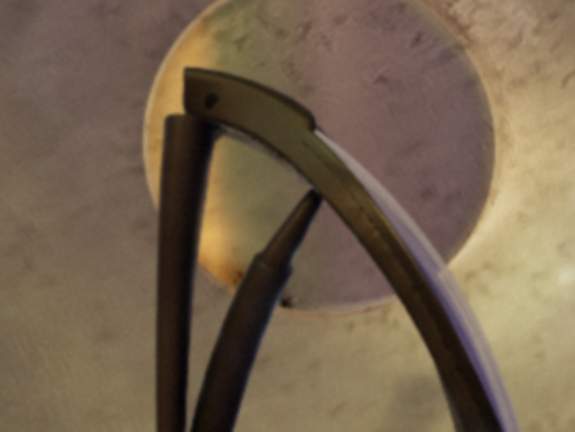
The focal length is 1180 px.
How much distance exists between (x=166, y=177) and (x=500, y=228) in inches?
5.73

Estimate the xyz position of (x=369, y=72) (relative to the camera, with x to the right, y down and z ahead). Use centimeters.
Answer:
(1.9, -3.4, 27.8)

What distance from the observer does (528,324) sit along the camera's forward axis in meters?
0.260

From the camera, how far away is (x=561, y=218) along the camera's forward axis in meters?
0.267

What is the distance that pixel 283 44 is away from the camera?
27.8 cm

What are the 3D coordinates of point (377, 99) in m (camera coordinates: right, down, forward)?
(0.021, -0.028, 0.277)

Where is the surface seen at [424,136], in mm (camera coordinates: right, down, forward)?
(32, -19, 277)

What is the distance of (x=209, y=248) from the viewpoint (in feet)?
0.888

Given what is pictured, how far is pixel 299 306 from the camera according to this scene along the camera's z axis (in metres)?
0.270

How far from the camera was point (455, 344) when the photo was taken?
0.125 meters

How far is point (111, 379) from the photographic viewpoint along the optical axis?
0.245 meters

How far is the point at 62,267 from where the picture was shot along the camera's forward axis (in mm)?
254

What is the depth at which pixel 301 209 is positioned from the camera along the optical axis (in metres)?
0.144
